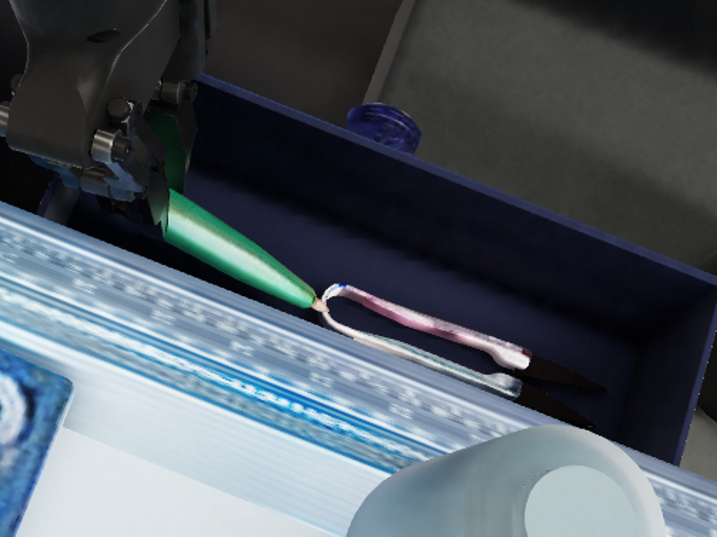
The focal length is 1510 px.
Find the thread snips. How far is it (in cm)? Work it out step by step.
Location: (521, 355)
Opposite edges: (325, 291), (607, 391)
Apparent span = √((607 − 325)² + (391 − 291)²) = 299 px
Actual span ≈ 11.2 cm
Depth = focal length × actual span ÷ apparent span = 1510 × 11.2 ÷ 299 = 56.6 cm
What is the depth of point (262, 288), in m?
0.546
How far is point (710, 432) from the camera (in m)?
0.938
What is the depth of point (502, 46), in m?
1.010
